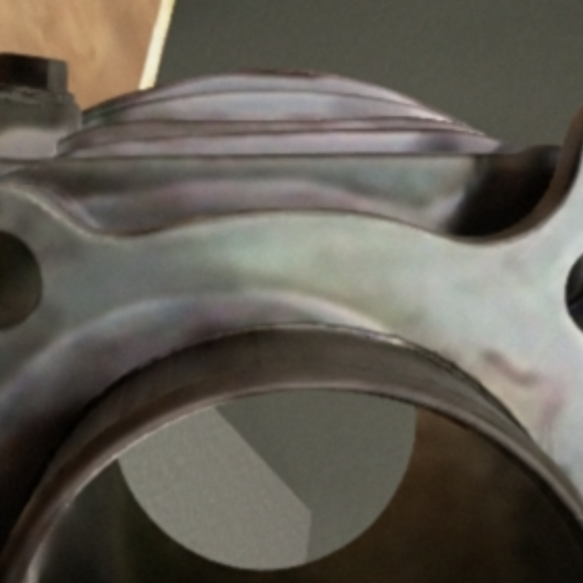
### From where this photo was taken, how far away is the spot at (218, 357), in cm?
The camera is 9.2 centimetres from the spot at (218, 357).

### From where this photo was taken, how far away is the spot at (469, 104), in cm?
The camera is 104.8 centimetres from the spot at (469, 104).

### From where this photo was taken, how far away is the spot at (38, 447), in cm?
The camera is 10.0 centimetres from the spot at (38, 447).

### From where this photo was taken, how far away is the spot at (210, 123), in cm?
The camera is 12.7 centimetres from the spot at (210, 123).

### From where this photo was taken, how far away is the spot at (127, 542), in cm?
The camera is 15.9 centimetres from the spot at (127, 542).

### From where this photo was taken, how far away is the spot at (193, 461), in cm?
The camera is 59.3 centimetres from the spot at (193, 461).

